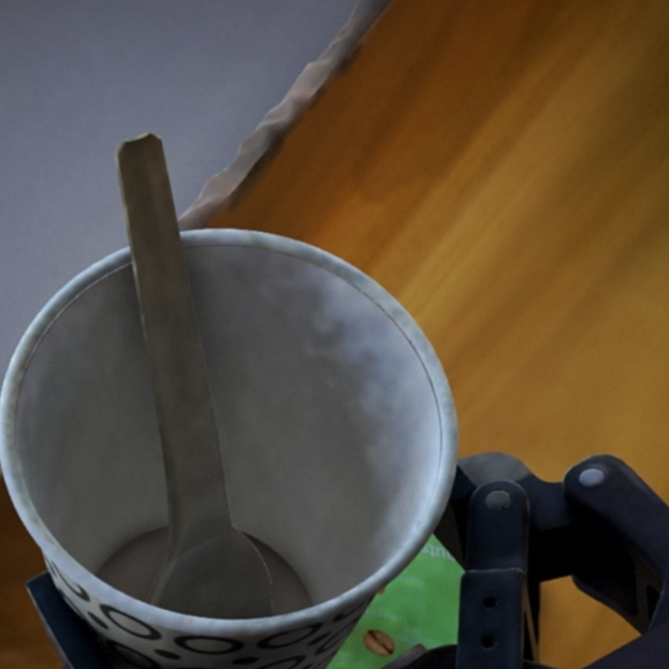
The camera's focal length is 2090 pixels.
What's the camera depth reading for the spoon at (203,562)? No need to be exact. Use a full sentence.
The camera is separated from the spoon at (203,562) by 47 centimeters.

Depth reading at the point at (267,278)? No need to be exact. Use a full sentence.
The estimated depth of the point at (267,278) from the camera is 43 centimeters.

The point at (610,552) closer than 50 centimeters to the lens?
Yes

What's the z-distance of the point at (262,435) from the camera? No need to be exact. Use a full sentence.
The range from the camera to the point at (262,435) is 48 centimeters.

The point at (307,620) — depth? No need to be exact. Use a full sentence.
Measured from the camera, the point at (307,620) is 38 centimeters away.

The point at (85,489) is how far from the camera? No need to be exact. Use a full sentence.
The distance from the camera to the point at (85,489) is 47 centimeters.

